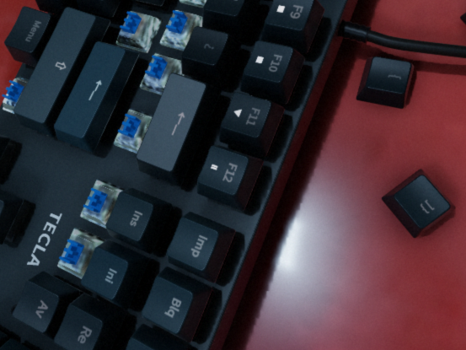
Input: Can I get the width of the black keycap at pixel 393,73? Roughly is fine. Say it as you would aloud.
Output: two centimetres
